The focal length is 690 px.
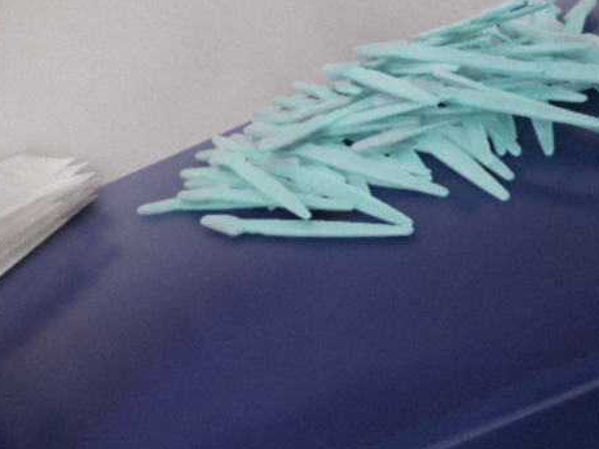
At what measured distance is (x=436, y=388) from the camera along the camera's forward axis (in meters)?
0.211

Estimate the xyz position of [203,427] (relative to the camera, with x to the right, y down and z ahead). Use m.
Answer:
(-0.033, 0.070, 0.242)

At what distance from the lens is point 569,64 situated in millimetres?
323

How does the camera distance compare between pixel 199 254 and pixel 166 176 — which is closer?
pixel 199 254

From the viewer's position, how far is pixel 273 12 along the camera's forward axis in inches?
21.85

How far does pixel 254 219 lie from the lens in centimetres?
38.0

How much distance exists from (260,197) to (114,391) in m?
0.136

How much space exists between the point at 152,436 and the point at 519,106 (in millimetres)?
204

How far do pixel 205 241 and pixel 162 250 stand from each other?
0.030 m

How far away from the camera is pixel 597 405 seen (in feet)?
0.626

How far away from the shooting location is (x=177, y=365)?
0.283 m

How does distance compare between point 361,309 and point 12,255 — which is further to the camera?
point 12,255

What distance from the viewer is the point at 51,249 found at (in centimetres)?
47.9

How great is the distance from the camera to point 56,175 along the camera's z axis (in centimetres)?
51.7

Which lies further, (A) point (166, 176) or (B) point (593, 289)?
(A) point (166, 176)

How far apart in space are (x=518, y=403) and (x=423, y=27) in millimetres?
435

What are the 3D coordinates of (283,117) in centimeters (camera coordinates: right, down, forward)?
(-1.0, -7.0, 44.7)

